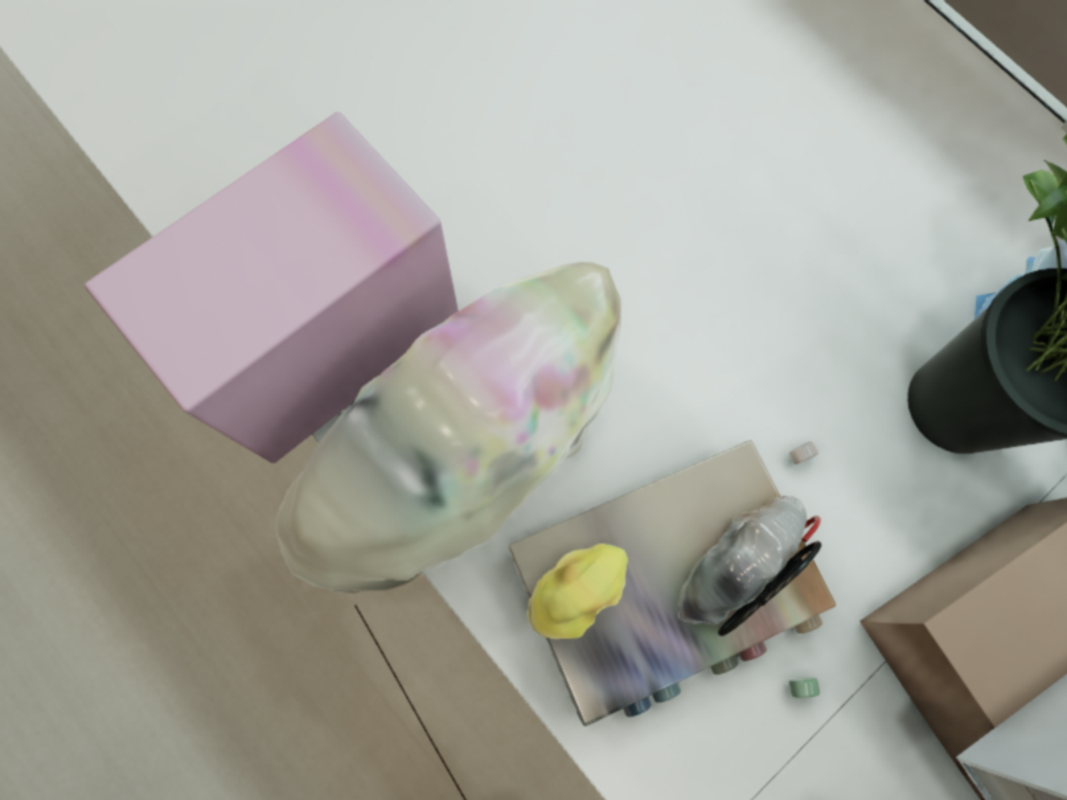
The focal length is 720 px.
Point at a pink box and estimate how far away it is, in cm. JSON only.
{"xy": [336, 224], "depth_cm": 44.1}
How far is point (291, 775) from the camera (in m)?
1.18
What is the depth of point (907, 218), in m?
0.64
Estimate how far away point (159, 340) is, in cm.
41.8
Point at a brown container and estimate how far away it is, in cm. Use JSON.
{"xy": [938, 644], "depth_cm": 45.8}
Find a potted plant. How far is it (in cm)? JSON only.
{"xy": [994, 394], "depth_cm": 47.6}
